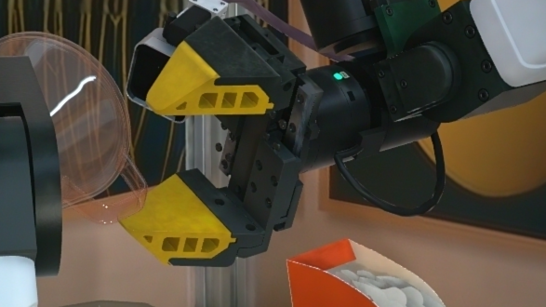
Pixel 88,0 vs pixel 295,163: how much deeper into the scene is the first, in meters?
About 0.50 m
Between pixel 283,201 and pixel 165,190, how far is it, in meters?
About 0.07 m
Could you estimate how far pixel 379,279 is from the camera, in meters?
About 1.67 m
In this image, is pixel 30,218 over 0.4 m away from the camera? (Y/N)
Y
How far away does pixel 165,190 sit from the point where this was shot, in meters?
About 1.40 m
